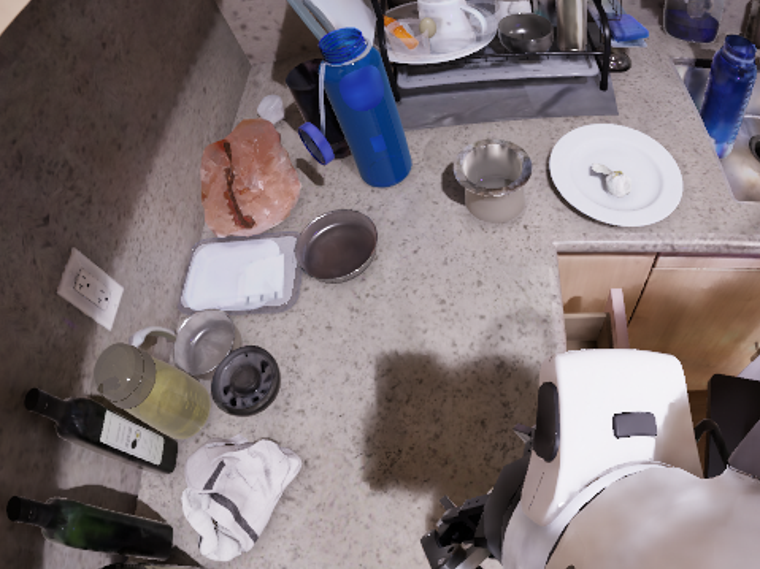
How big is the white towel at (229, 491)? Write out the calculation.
Real size ≈ 13.1 cm
Endpoints: (185, 465), (271, 516)
Size in the image = √((271 - 185)² + (516 - 465)²) = 100 px
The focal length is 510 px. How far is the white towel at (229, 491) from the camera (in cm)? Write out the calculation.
Distance = focal length × real size / size in the image = 510 × 13.1 / 100 = 66.8 cm
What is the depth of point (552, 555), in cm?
15.6
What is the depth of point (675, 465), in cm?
16.7
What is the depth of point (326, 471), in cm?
66.4
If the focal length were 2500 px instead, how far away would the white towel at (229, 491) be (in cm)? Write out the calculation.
Distance = focal length × real size / size in the image = 2500 × 13.1 / 100 = 327.5 cm
